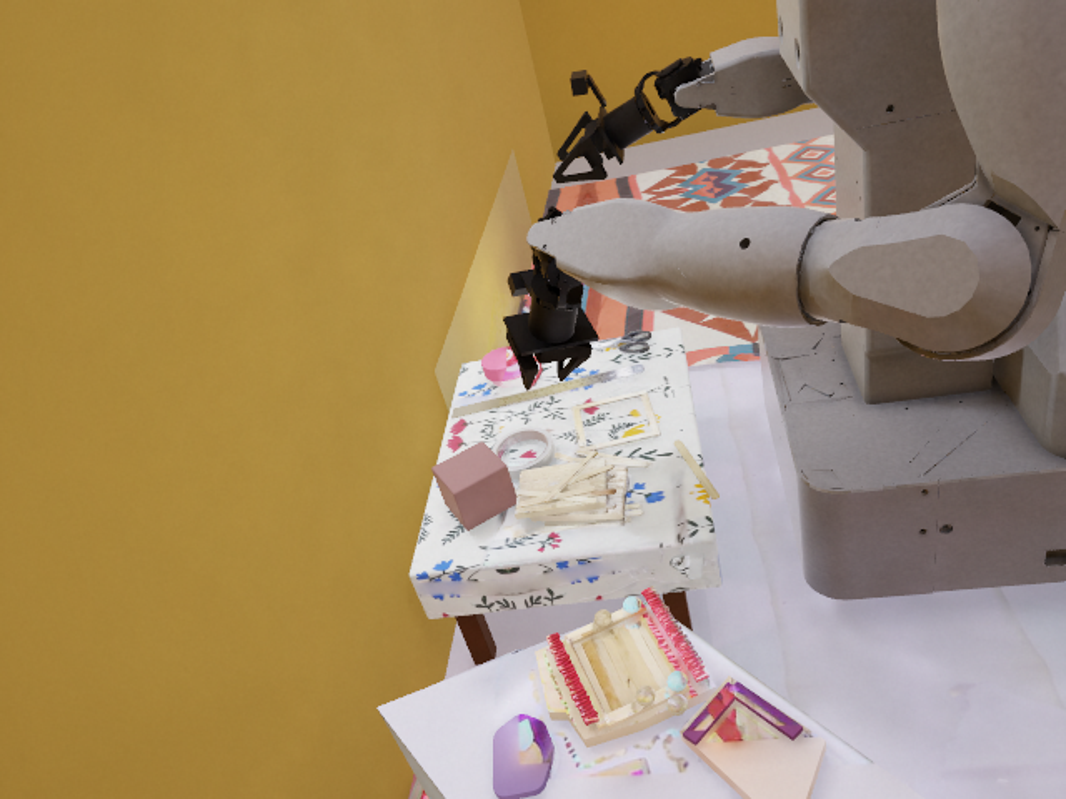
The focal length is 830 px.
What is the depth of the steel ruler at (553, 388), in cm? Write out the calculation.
True span ≈ 32.3 cm
Endpoints: (453, 413), (644, 367)
Span in the image = √((644 − 453)² + (413 − 367)²) = 196 px
Distance from the camera = focal length × true span ÷ span in the image = 830 × 32.3 ÷ 196 = 136.8 cm
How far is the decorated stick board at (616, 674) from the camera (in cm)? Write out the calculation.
True span ≈ 15.0 cm
Endpoints: (548, 707), (689, 639)
Span in the image = √((689 − 548)² + (707 − 639)²) = 157 px
Distance from the camera = focal length × true span ÷ span in the image = 830 × 15.0 ÷ 157 = 79.3 cm
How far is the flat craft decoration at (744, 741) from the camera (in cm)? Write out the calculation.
True span ≈ 11.2 cm
Endpoints: (697, 710), (814, 788)
Span in the image = √((814 − 697)² + (788 − 710)²) = 141 px
Distance from the camera = focal length × true span ÷ span in the image = 830 × 11.2 ÷ 141 = 65.9 cm
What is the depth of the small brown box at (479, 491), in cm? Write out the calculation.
True span ≈ 10.2 cm
Endpoints: (459, 452), (493, 517)
Span in the image = √((493 − 459)² + (517 − 452)²) = 73 px
Distance from the camera = focal length × true span ÷ span in the image = 830 × 10.2 ÷ 73 = 116.0 cm
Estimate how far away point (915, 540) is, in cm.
101.1
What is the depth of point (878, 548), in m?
1.024
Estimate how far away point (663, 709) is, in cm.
75.5
